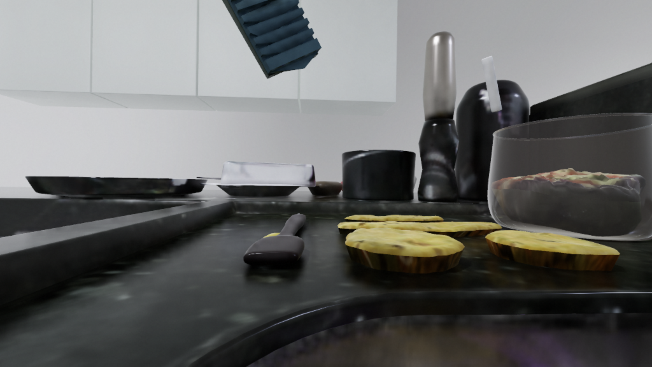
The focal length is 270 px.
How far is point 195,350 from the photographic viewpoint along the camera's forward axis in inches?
3.17

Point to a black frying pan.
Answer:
(96, 187)

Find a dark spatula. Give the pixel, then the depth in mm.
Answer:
[271,244], 174 mm

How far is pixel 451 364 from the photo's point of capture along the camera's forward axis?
128mm

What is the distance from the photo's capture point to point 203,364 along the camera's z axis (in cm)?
7.6

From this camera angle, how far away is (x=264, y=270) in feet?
0.508

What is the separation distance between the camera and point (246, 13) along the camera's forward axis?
98 millimetres

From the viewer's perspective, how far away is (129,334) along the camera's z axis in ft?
0.290

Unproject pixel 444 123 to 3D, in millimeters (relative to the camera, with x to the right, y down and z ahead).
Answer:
(212, -106, 486)

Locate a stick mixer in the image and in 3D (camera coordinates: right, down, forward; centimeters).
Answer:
(442,144), at (20.7, -6.9, 48.1)

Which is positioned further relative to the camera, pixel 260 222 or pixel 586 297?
pixel 260 222

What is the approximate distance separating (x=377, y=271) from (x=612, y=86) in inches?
18.65

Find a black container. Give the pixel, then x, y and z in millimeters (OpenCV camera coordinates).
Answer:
(379,166), at (99, -31, 502)

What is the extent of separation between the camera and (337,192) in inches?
28.16

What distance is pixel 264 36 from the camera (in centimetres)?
9.9

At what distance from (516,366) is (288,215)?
0.328 meters

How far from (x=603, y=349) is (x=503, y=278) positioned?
0.050 metres

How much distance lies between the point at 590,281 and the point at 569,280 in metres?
0.010

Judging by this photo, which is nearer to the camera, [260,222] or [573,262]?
[573,262]

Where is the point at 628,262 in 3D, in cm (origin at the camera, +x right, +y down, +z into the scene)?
(20.5, 5.3, 18.4)

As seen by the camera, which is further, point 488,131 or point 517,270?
point 488,131
